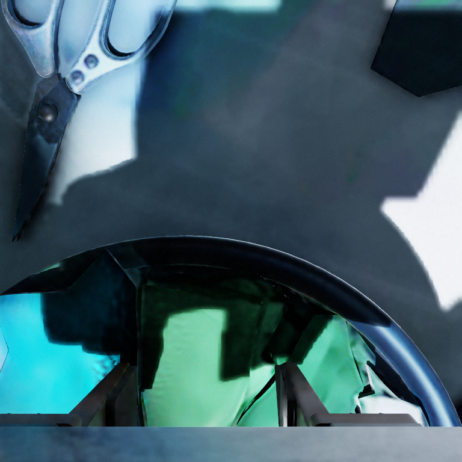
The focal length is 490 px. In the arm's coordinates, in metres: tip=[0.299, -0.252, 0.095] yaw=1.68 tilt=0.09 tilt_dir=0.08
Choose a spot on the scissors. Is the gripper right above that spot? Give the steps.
Scissors: pixel (47, 136)
Spot straight below the gripper: (209, 375)
Error right in the picture: about -0.094 m
Error up in the picture: about 0.105 m
Picture right, in the arm's axes = (cos(yaw), sin(yaw)) = (cos(1.68), sin(1.68)) = (-0.109, 0.994)
Picture up, in the arm's axes = (-sin(yaw), cos(yaw)) = (-0.994, -0.109)
Move = error right * picture right + error up * picture up = -0.094 * (-0.109, 0.994) + 0.105 * (-0.994, -0.109) = (-0.094, -0.105) m
Target = tip + move = (0.299, -0.252) + (-0.094, -0.105) = (0.205, -0.357) m
Length of the move = sqrt((-0.094)^2 + (-0.105)^2) = 0.141 m
Lined up (within 0.02 m)? 0.141 >= 0.02, so no
